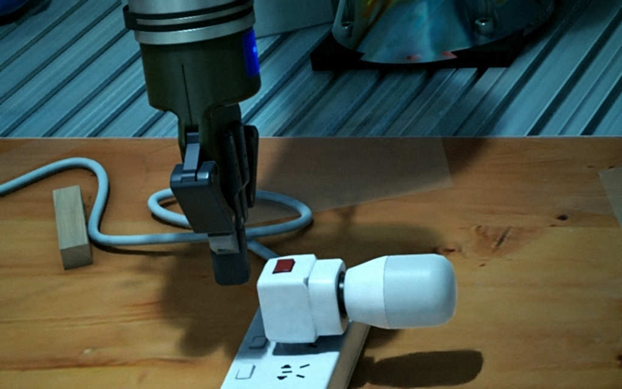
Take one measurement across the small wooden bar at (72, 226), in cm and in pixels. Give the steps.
Physical span ≈ 2.3 cm
Edge pixels: (57, 229), (86, 225)
Apparent span = √((86 - 57)² + (229 - 225)²) = 29 px
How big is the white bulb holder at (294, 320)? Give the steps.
Physical span ≈ 6.1 cm
Edge pixels: (299, 255), (306, 347)
Apparent span = √((306 - 299)² + (347 - 255)²) = 92 px
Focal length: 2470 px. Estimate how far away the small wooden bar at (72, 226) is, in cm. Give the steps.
Depth = focal length · physical span / apparent span = 2470 · 2.3 / 29 = 195.9 cm
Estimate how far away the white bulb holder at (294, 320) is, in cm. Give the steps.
Depth = focal length · physical span / apparent span = 2470 · 6.1 / 92 = 163.8 cm
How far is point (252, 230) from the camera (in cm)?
186.3
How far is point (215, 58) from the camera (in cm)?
157.8
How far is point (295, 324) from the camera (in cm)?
162.0
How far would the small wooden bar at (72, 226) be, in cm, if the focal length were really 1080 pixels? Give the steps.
Depth = focal length · physical span / apparent span = 1080 · 2.3 / 29 = 85.7 cm
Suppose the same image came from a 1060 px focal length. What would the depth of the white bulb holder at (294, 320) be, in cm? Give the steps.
Depth = focal length · physical span / apparent span = 1060 · 6.1 / 92 = 70.3 cm
